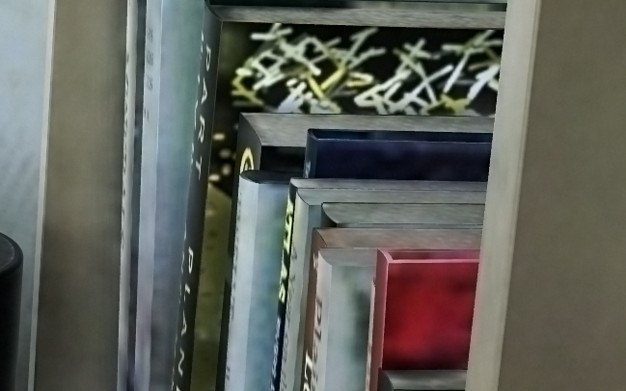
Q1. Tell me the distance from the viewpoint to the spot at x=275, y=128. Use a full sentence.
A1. From where the picture was taken, the spot at x=275, y=128 is about 1014 millimetres away.

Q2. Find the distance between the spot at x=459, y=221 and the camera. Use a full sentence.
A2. Looking through the camera, the spot at x=459, y=221 is about 921 millimetres away.

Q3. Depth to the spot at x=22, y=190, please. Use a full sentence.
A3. The spot at x=22, y=190 sits 1241 millimetres from the camera.

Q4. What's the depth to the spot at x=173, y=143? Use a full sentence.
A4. Looking through the camera, the spot at x=173, y=143 is about 1074 millimetres away.

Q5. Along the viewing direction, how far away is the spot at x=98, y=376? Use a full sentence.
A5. From the viewpoint of this photo, the spot at x=98, y=376 is 1148 millimetres away.

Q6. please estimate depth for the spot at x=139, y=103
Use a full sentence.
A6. Relative to the camera, the spot at x=139, y=103 sits at a depth of 1091 millimetres.

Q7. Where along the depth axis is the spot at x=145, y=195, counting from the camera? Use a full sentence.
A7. The camera sees the spot at x=145, y=195 at a depth of 1087 millimetres.

